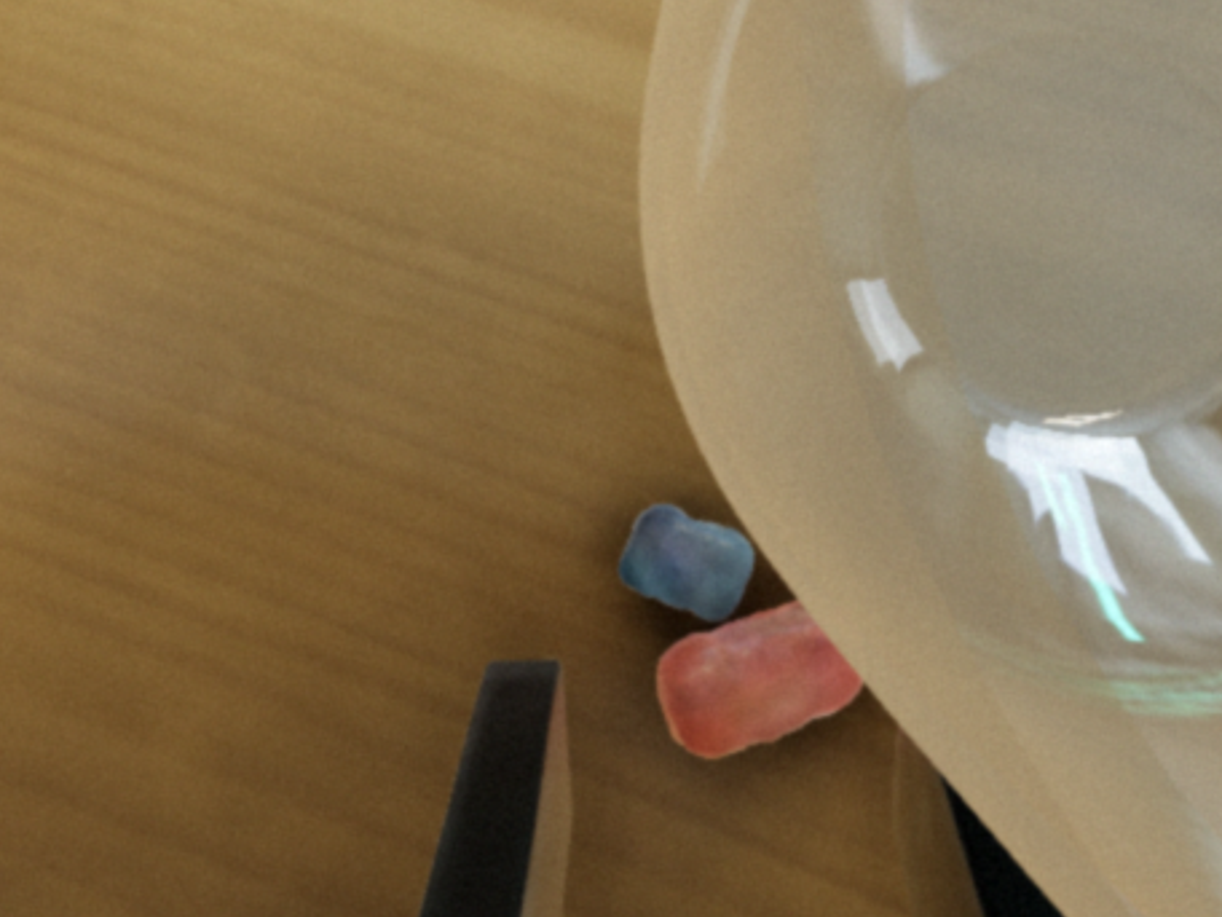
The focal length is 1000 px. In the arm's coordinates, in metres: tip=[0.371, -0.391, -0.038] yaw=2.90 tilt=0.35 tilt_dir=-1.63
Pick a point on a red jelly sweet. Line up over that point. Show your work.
Red jelly sweet: at (724, 674)
Where the gripper would land: (737, 699)
Error right in the picture ≈ -0.002 m
Error up in the picture ≈ 0.003 m
Picture right, in the arm's axes = (cos(yaw), sin(yaw)) = (cos(2.90), sin(2.90)) = (-0.971, 0.239)
Picture up, in the arm's axes = (-sin(yaw), cos(yaw)) = (-0.239, -0.971)
Move = error right × picture right + error up × picture up = -0.002 × (-0.971, 0.239) + 0.003 × (-0.239, -0.971) = (0.001, -0.003) m
Goal = tip + move = (0.371, -0.391) + (0.001, -0.003) = (0.372, -0.394) m
Distance to move = √(0.001² + (-0.003)²) = 0.003 m
Already lined up (within 0.02 m)? 0.003 < 0.02, so yes
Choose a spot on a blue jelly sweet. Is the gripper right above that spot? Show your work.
Blue jelly sweet: at (711, 561)
Where the gripper would land: (737, 699)
Error right in the picture ≈ -0.003 m
Error up in the picture ≈ 0.012 m
Picture right, in the arm's axes = (cos(yaw), sin(yaw)) = (cos(2.90), sin(2.90)) = (-0.971, 0.239)
Picture up, in the arm's axes = (-sin(yaw), cos(yaw)) = (-0.239, -0.971)
Move = error right × picture right + error up × picture up = -0.003 × (-0.971, 0.239) + 0.012 × (-0.239, -0.971) = (0.000, -0.012) m
Goal = tip + move = (0.371, -0.391) + (0.000, -0.012) = (0.371, -0.403) m
Distance to move = √(0.000² + (-0.012)²) = 0.012 m
Lined up (within 0.02 m)? 0.012 < 0.02, so yes
